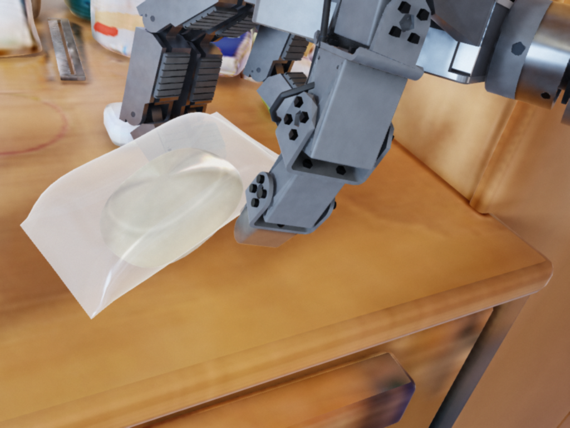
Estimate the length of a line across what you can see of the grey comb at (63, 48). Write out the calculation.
True size ≈ 2.1 cm
Edges: (54, 51), (76, 46)
Size in pixels = √((76 - 54)² + (51 - 46)²) = 23 px
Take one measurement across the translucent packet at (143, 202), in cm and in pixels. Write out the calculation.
True size ≈ 10.7 cm
Edges: (50, 265), (246, 134)
Size in pixels = √((246 - 50)² + (265 - 134)²) = 236 px
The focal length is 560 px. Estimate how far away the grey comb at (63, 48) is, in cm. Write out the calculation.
Distance from the camera = focal length × true size / size in pixels = 560 × 2.1 / 23 = 51.1 cm
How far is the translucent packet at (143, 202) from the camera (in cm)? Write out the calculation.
Distance from the camera = focal length × true size / size in pixels = 560 × 10.7 / 236 = 25.4 cm
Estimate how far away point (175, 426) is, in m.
0.26
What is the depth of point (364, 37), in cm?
19.2
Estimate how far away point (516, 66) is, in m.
0.23
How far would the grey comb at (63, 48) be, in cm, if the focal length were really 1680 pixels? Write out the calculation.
Distance from the camera = focal length × true size / size in pixels = 1680 × 2.1 / 23 = 153.4 cm
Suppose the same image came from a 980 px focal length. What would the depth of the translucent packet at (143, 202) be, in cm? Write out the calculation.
Distance from the camera = focal length × true size / size in pixels = 980 × 10.7 / 236 = 44.4 cm
